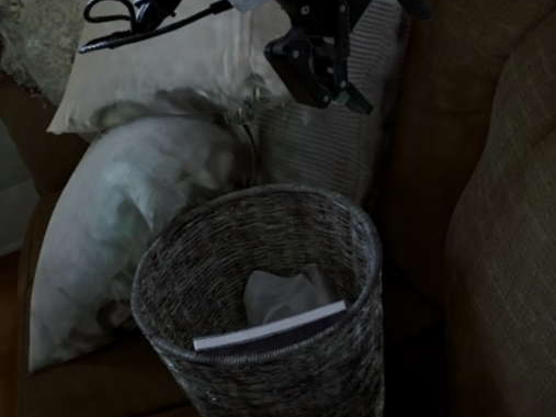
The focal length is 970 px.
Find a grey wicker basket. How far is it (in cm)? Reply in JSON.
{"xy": [260, 397], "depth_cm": 97.0}
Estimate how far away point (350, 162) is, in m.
1.227
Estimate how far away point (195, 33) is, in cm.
118.8
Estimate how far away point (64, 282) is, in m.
1.319
